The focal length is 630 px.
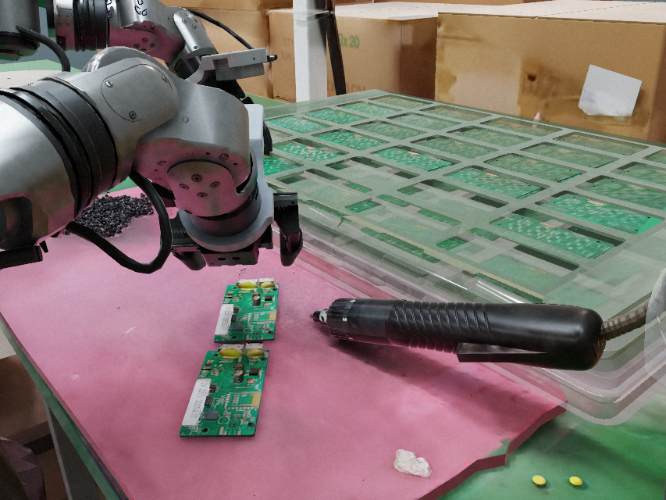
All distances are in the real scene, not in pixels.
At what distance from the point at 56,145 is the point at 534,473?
12.23 inches

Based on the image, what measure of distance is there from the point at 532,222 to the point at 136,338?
0.348 metres

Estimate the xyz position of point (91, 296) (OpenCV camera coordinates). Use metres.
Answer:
(-0.217, 0.042, 0.562)

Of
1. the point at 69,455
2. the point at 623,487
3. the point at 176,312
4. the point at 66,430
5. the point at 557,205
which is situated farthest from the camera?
the point at 69,455

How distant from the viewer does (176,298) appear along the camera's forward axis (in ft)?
1.823

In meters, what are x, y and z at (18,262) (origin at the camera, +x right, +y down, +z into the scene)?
(-0.133, 0.005, 0.265)

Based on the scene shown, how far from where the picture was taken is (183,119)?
1.077ft

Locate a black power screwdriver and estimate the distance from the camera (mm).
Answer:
[512,328], 372 mm

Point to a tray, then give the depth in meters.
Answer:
(429, 224), 0.570 meters

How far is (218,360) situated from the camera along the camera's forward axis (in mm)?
461

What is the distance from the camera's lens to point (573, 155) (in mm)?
728

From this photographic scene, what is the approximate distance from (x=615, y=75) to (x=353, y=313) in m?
0.938

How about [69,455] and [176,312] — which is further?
[69,455]

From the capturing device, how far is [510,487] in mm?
359

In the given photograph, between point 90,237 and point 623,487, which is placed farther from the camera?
point 623,487

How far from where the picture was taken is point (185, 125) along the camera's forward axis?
327 mm

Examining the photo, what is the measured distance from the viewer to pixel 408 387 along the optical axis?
16.98 inches

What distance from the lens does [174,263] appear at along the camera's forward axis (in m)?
0.620

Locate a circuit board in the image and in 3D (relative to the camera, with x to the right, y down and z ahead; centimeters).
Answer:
(222, 393), at (-7.5, 9.7, 42.5)

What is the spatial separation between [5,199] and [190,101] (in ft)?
0.386
